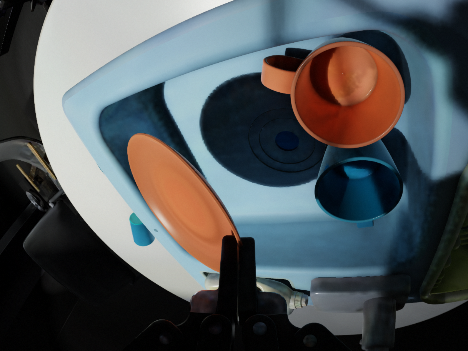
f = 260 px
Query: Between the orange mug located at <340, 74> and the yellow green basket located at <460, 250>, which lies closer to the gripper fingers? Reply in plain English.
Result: The orange mug sits closer.
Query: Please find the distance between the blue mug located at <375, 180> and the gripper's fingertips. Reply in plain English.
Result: 11.8 cm in a straight line.
